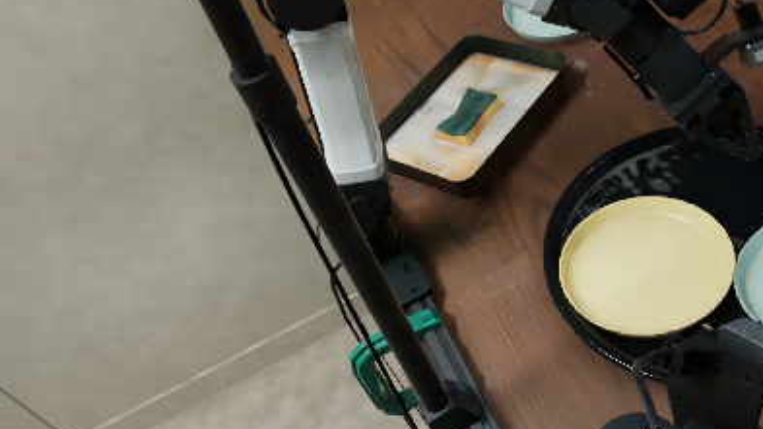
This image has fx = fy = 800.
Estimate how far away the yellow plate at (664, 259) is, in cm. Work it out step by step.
Real size ≈ 18.7 cm
Opposite edges: (559, 266), (735, 266)
Apparent size = 735 - 559 = 176 px
Depth = focal length · real size / apparent size = 800 · 18.7 / 176 = 85.0 cm
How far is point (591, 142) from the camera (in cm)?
103.2
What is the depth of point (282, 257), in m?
1.680
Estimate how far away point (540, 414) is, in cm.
78.8
